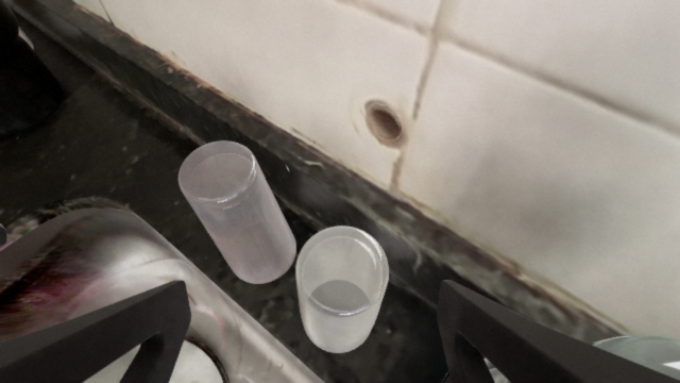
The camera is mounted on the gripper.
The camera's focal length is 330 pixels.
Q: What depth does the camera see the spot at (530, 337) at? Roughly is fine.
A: 6 centimetres
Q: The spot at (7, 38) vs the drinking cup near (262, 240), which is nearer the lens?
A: The drinking cup near (262, 240)
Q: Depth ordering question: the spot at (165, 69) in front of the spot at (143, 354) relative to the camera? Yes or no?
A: No
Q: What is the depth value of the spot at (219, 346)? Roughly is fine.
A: 41 centimetres
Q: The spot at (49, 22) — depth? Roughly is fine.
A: 43 centimetres
